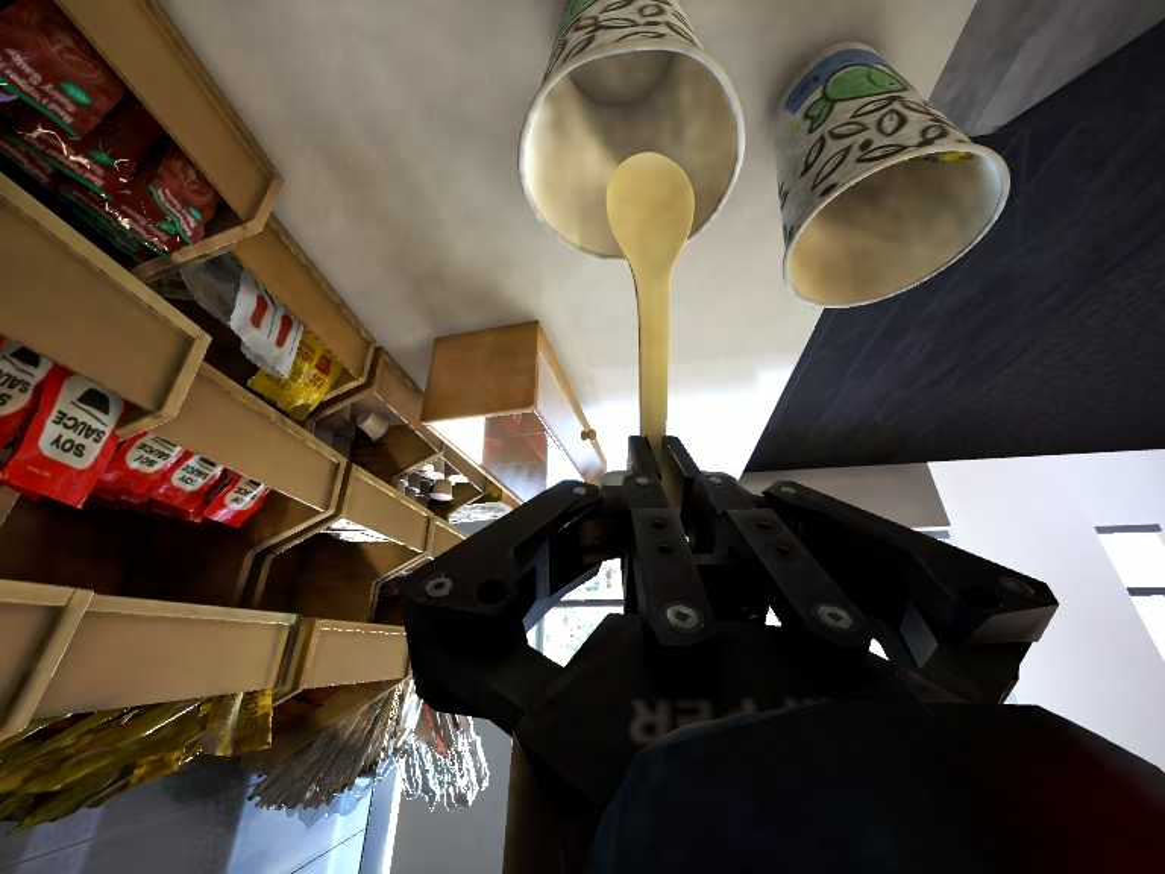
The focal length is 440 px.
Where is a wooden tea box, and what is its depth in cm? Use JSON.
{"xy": [519, 416], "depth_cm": 39.1}
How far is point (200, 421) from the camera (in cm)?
25.7
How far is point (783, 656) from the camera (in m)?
0.07
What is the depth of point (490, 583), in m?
0.08
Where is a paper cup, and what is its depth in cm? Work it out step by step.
Pixel: (942, 219)
Edge pixels: (770, 119), (945, 266)
Span in the image = √((945 - 770)² + (266 - 119)²) = 229 px
Actual span ≈ 12.4 cm
Distance from the camera = focal length · actual span / span in the image = 440 · 12.4 / 229 = 23.8 cm
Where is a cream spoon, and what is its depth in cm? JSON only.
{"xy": [637, 193], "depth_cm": 18.4}
